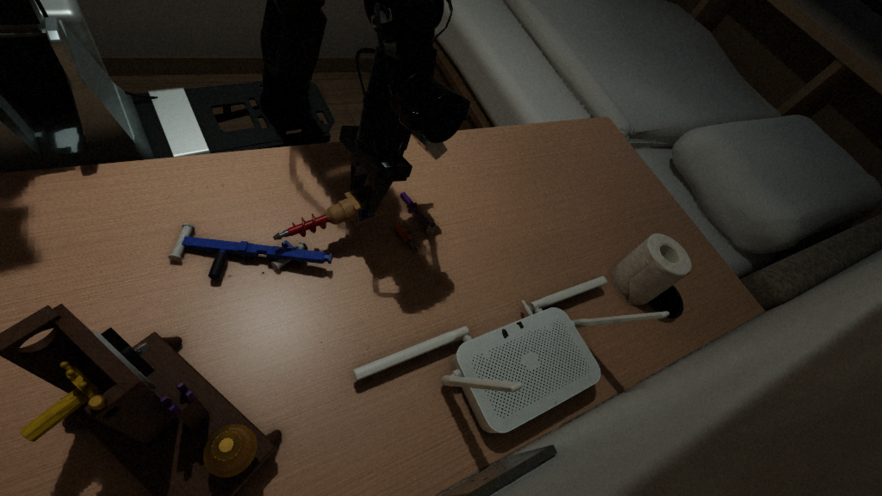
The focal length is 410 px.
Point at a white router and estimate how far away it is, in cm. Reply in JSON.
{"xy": [527, 362], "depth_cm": 55.2}
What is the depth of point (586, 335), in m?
0.651
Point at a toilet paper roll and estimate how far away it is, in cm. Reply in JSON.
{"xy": [647, 280], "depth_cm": 66.9}
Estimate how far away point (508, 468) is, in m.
0.332
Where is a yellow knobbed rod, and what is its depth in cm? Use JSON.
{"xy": [96, 381], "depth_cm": 32.3}
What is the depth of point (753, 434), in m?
0.172
